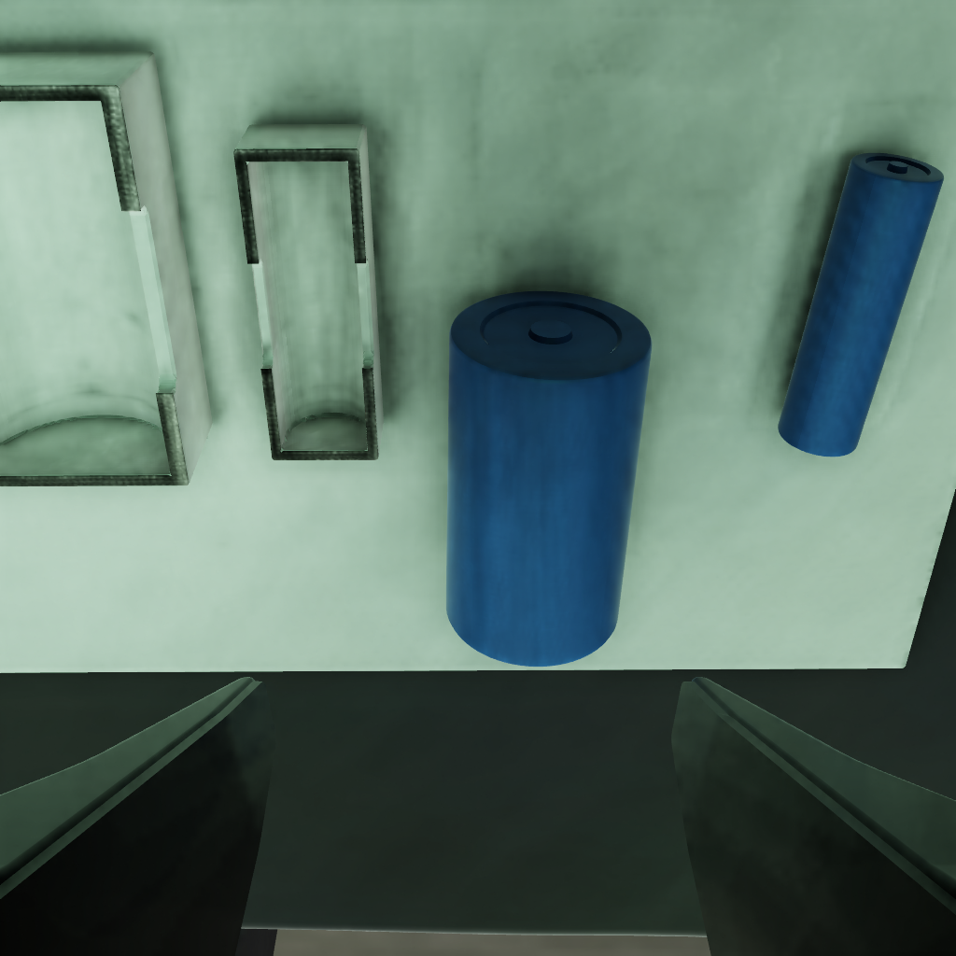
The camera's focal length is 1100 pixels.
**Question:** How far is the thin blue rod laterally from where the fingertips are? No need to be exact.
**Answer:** Right: 0.06 metres.

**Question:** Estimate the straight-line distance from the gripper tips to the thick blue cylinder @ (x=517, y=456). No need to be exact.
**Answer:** 0.05 metres.

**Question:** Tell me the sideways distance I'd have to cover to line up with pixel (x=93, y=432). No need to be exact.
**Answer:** Left: 0.07 metres.

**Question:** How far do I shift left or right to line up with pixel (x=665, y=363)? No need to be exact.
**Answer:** Right: 0.03 metres.

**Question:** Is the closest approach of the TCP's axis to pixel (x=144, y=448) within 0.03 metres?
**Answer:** No.

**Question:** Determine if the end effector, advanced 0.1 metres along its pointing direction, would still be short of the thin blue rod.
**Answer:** No.

